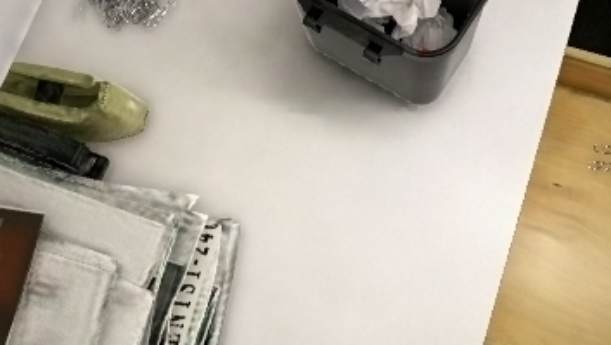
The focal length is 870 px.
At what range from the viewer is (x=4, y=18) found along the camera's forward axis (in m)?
0.455

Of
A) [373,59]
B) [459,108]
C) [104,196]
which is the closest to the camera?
[373,59]

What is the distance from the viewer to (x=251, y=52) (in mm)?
960

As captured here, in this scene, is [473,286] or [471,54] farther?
[471,54]

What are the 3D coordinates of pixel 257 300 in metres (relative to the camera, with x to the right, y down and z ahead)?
(-0.048, 0.128, 0.887)

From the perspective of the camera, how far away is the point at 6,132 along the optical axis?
0.911 metres

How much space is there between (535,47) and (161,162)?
420mm

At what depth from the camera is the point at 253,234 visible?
2.971ft

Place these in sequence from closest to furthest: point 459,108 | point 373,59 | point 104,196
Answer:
point 373,59 < point 104,196 < point 459,108

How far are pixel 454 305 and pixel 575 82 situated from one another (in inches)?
14.15

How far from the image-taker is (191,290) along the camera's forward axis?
2.883ft

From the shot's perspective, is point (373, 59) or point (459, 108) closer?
point (373, 59)

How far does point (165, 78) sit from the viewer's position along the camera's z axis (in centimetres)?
96.4

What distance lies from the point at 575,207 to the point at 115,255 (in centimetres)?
54.0

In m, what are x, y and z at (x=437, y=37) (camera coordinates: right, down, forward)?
(0.134, -0.138, 0.877)

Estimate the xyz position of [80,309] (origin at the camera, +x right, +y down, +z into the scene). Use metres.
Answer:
(-0.201, 0.122, 0.801)

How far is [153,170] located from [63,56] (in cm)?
17.5

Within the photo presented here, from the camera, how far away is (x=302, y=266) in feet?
2.923

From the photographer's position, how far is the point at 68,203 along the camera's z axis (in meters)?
0.850

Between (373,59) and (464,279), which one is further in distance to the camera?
(464,279)

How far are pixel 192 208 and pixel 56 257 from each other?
15.6 cm

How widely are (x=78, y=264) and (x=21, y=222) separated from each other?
2.65 inches

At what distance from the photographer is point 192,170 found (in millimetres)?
932
